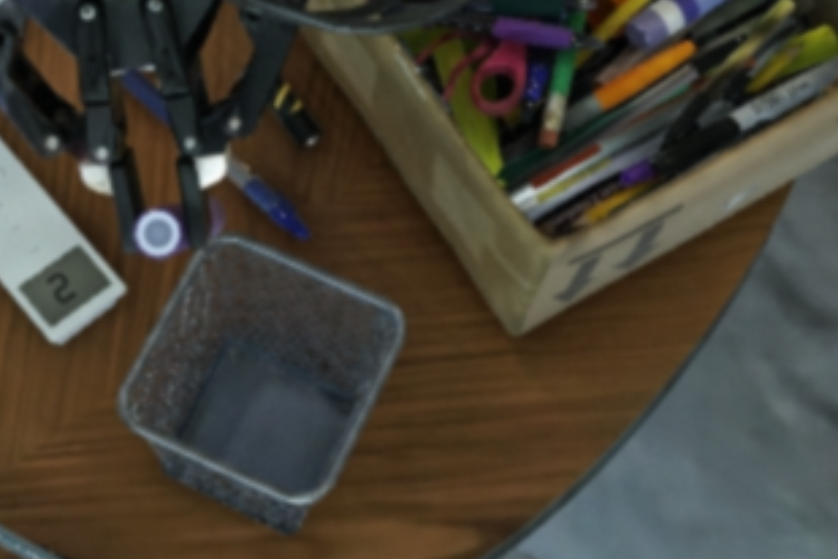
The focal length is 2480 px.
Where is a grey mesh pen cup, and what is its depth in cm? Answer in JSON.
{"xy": [242, 411], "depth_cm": 114.8}
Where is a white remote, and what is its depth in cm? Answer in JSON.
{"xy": [14, 251], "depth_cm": 116.6}
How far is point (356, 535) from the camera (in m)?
1.125
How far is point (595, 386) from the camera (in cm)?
116.4
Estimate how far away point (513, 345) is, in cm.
117.2
